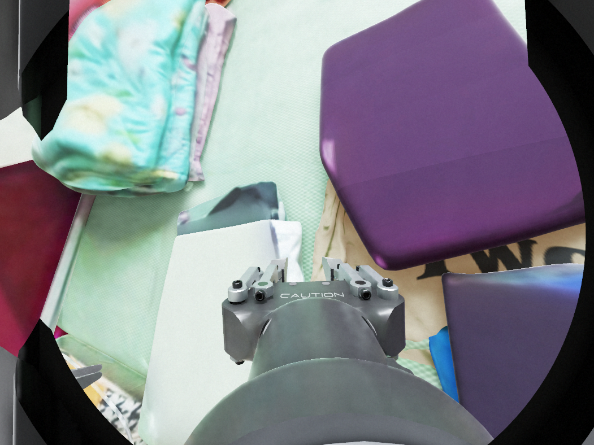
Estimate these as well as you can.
Prompt: How long would a straight line from the folded lilac blanket located at column 222, row 21 to pixel column 345, row 271 be? I need it in millimetres.
Response: 681

Prompt: So how far is pixel column 365, row 122 from pixel column 177, row 93? I need it in millimetres.
Response: 389

Prompt: Distance of the folded lilac blanket located at column 222, row 21 from the lens? I need it in millimetres.
Response: 522

Prompt: How far does pixel column 337, row 251 lie from the point of view of this shot? I need it in millimetres.
Response: 308

